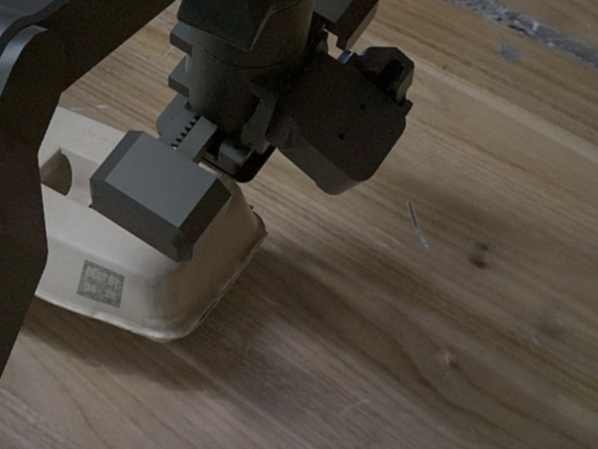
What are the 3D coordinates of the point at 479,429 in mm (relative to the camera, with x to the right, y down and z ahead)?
(96, 110, 747)

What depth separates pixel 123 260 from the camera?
0.734m

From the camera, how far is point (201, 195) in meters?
0.677

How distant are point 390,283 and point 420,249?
0.105 ft

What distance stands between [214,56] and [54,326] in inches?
8.78

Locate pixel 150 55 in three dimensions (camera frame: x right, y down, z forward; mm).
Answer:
(-101, -115, 950)

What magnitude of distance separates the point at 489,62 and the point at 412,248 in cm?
17.9

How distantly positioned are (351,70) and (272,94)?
51 millimetres

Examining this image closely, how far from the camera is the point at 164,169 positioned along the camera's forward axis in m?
0.680

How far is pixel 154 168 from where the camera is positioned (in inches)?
26.78

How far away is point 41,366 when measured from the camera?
2.538ft

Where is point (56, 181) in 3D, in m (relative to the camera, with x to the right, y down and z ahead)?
(-0.147, -0.026, 0.847)

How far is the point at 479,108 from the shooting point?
91.6 cm

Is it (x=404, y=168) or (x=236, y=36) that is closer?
(x=236, y=36)

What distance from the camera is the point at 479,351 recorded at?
78.2 cm

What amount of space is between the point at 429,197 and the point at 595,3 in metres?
0.229

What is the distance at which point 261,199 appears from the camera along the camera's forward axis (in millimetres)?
860

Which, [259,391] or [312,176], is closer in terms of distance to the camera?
[312,176]

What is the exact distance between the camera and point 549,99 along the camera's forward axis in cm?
92.2

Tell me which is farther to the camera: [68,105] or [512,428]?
[68,105]

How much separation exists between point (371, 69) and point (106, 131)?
0.188 meters

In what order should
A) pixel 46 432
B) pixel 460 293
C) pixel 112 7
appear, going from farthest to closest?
pixel 460 293 > pixel 46 432 > pixel 112 7

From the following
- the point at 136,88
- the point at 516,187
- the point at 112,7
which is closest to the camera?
the point at 112,7
